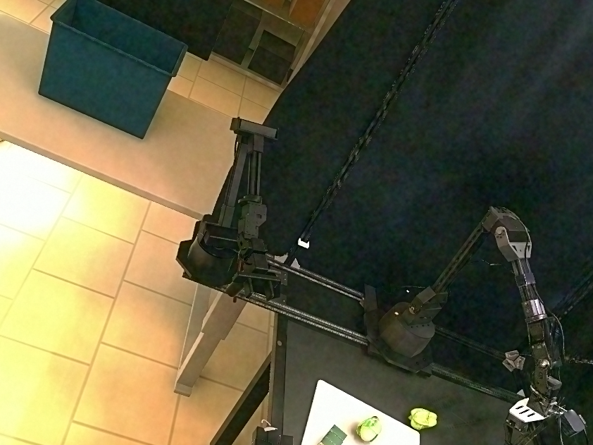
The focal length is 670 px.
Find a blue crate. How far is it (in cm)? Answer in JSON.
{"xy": [135, 65], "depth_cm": 184.9}
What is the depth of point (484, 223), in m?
1.514
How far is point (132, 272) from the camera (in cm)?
264.8
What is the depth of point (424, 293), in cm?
165.4
